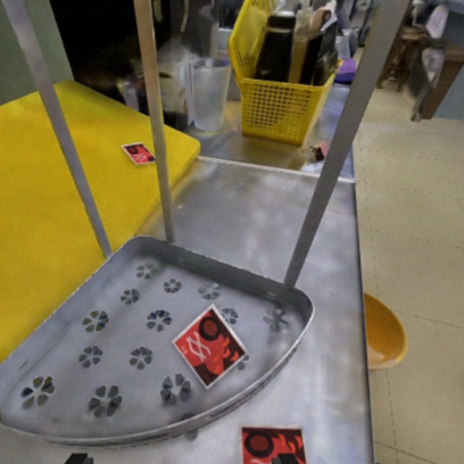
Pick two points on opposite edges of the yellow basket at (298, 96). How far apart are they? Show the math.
True span ≈ 26.1 cm
Opposite edges: (232, 30), (337, 72)
Span in the image = √((337 - 232)² + (72 - 30)²) = 113 px
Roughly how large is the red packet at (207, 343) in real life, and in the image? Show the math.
True span ≈ 6.1 cm
Opposite edges: (192, 322), (228, 371)
Span in the image = √((228 - 192)² + (371 - 322)²) = 61 px
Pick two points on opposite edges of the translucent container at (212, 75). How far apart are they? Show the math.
True span ≈ 9.0 cm
Opposite edges: (192, 94), (227, 94)
Span in the image = 227 - 192 = 35 px
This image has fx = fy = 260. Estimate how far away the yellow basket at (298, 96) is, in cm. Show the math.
Distance = focal length × true span / span in the image = 260 × 26.1 / 113 = 60.1 cm
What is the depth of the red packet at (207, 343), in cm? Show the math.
Distance = focal length × true span / span in the image = 260 × 6.1 / 61 = 26.0 cm
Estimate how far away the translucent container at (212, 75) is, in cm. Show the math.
Distance = focal length × true span / span in the image = 260 × 9.0 / 35 = 66.9 cm
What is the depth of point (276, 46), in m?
0.568
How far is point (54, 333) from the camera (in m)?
0.269
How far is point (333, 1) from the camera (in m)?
0.597
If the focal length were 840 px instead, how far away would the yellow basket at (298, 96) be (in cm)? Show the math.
Distance = focal length × true span / span in the image = 840 × 26.1 / 113 = 194.0 cm
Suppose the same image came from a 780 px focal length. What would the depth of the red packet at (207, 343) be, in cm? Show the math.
Distance = focal length × true span / span in the image = 780 × 6.1 / 61 = 78.0 cm
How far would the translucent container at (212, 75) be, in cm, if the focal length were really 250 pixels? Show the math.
Distance = focal length × true span / span in the image = 250 × 9.0 / 35 = 64.3 cm
